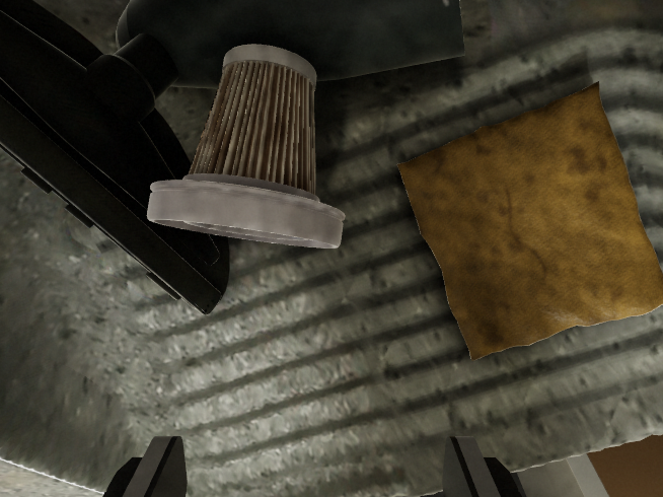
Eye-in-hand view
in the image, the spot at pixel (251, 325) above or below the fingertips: Above.
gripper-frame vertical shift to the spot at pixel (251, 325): Down 5 centimeters.
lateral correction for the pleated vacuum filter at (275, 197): Left 2 centimeters.
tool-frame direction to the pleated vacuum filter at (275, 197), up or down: Up.
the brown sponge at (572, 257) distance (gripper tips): 20 centimeters.
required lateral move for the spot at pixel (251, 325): Left.
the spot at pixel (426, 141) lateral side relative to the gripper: Right.
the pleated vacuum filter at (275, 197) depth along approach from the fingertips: 9 centimeters.
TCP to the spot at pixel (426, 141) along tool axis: 17 centimeters.
